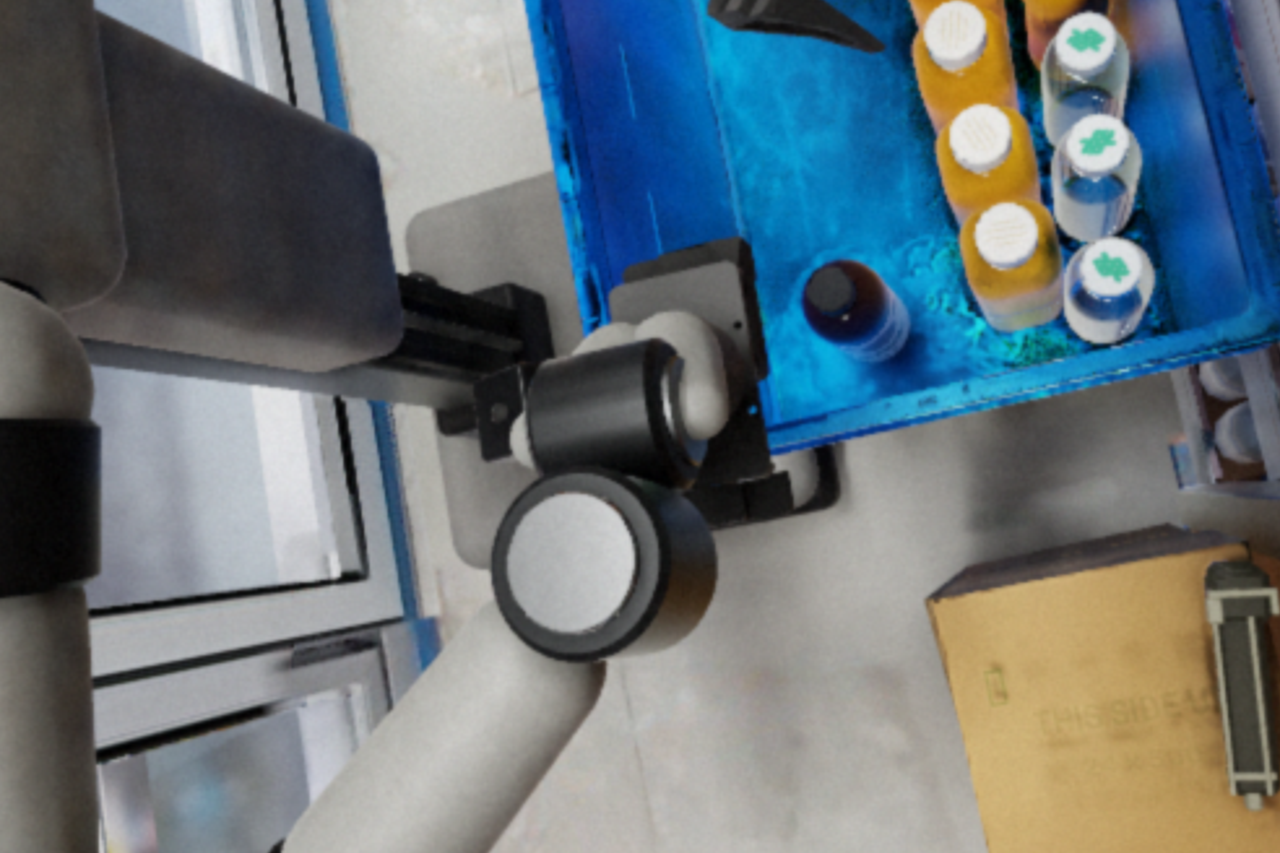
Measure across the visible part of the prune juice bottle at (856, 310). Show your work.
Real span: about 6.0 cm
Edge pixels: (827, 340), (884, 283)
Span in pixels = sqrt((884 - 827)^2 + (340 - 283)^2) = 81 px
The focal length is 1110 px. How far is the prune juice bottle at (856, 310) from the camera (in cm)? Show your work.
Distance = focal length * real span / span in pixels = 1110 * 6.0 / 81 = 82.2 cm
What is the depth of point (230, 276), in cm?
64.9
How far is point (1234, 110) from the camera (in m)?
0.616
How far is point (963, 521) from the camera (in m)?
1.380
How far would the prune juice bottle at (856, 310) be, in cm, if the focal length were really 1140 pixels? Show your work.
Distance = focal length * real span / span in pixels = 1140 * 6.0 / 81 = 84.4 cm
